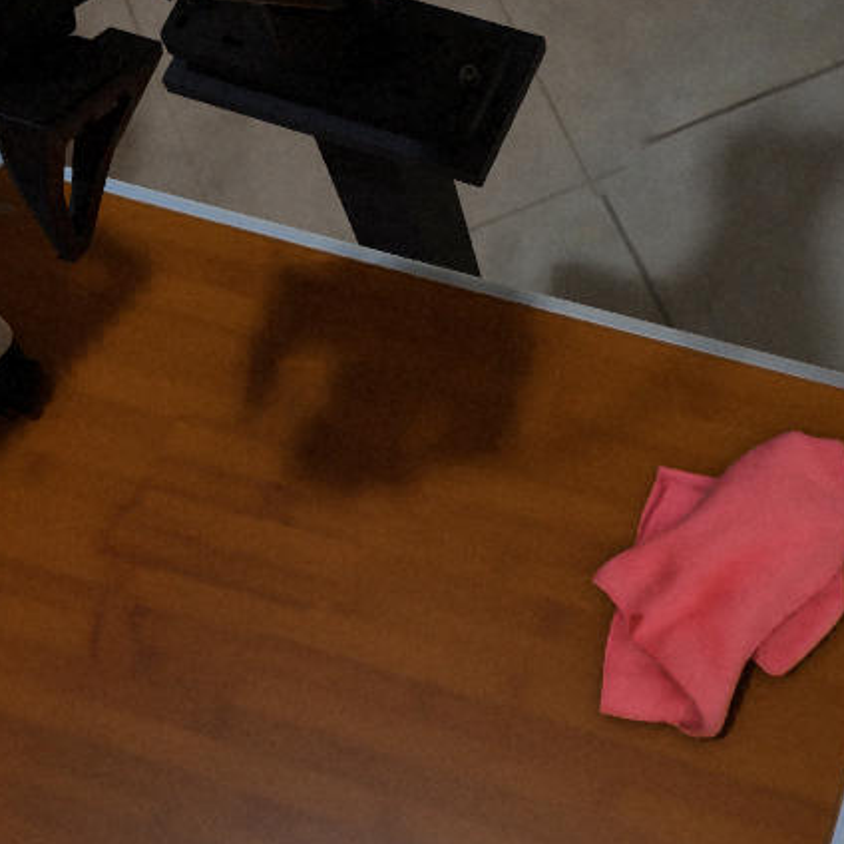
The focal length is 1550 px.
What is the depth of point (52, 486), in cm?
86.3
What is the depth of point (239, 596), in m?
0.836
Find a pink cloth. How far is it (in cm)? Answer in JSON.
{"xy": [755, 530], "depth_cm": 80.8}
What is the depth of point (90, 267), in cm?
90.7
